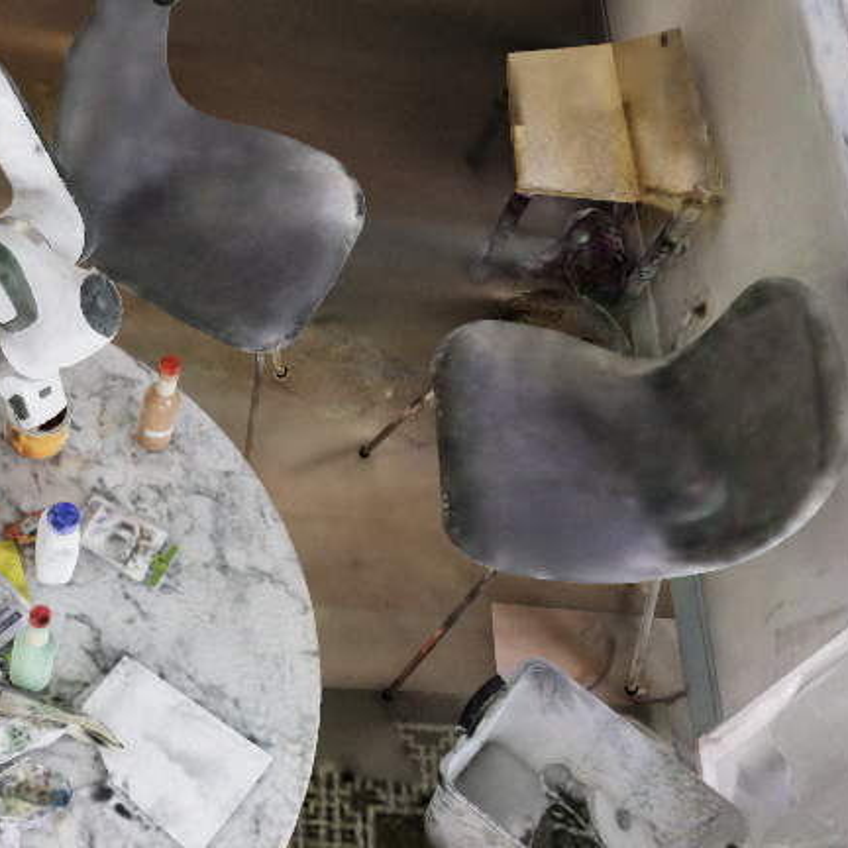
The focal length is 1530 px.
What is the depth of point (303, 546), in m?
2.85
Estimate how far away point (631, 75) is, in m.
3.16
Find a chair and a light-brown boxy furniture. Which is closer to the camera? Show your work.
Chair: pixel (570, 428), depth ≈ 254.9 cm
Light-brown boxy furniture: pixel (621, 97), depth ≈ 315.0 cm
Comparison: 254.9 < 315.0
Closer to the camera: chair
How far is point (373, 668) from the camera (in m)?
2.74
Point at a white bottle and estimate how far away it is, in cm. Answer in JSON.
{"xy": [55, 556], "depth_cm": 181.5}
